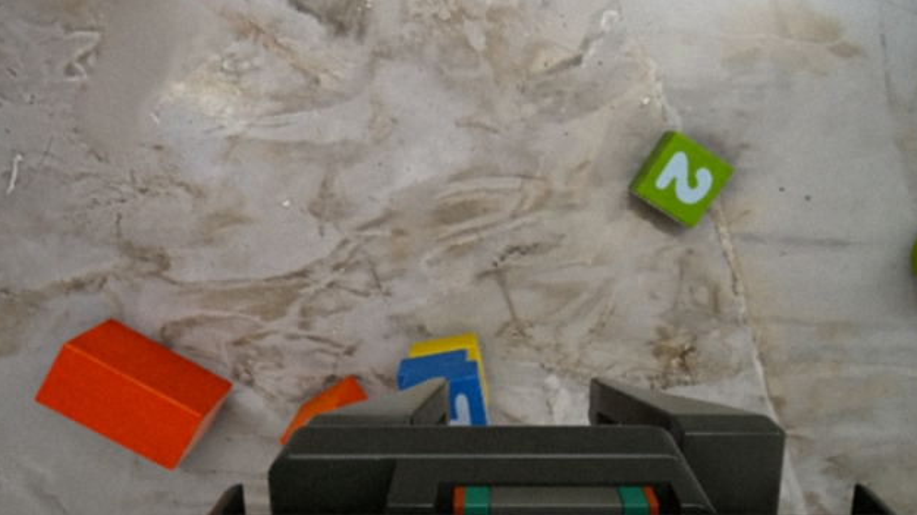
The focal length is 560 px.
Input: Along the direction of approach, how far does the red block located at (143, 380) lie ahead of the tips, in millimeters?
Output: ~39 millimetres
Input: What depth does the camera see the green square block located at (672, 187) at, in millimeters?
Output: ~221 millimetres
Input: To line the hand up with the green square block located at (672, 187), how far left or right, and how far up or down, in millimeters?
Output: 64 millimetres right and 59 millimetres up
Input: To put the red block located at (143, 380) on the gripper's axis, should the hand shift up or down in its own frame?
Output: down
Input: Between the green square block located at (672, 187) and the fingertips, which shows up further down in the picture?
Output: the fingertips
